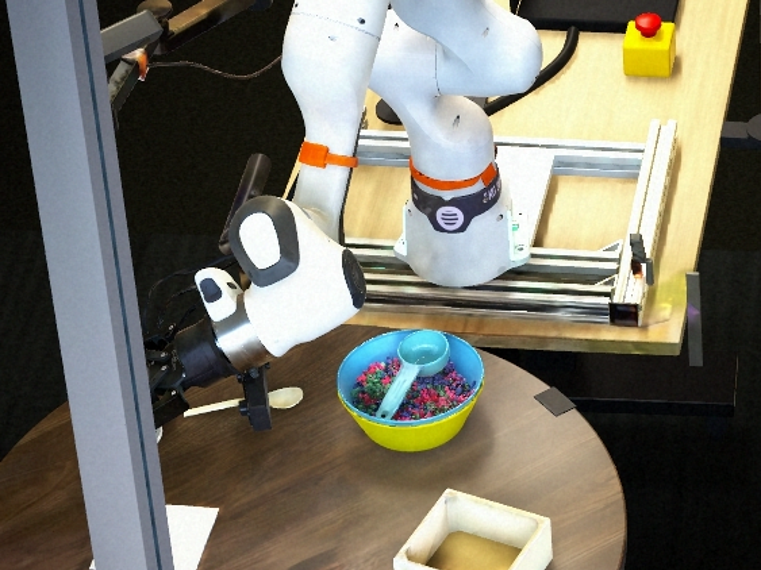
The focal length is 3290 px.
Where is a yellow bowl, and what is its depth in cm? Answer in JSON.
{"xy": [391, 441], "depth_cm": 384.4}
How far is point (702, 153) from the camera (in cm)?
468.6
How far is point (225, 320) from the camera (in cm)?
381.8
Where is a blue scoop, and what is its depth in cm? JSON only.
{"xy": [429, 359], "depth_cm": 392.0}
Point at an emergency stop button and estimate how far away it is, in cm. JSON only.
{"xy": [657, 50], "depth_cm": 480.7}
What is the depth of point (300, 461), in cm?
387.0
